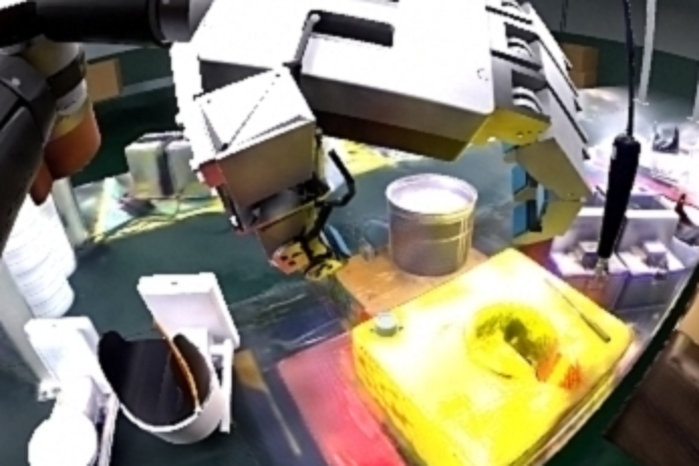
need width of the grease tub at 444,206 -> I'd estimate 115 mm.
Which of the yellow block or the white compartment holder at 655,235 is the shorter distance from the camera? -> The yellow block sits closer.
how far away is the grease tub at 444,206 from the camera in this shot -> The depth is 556 mm.
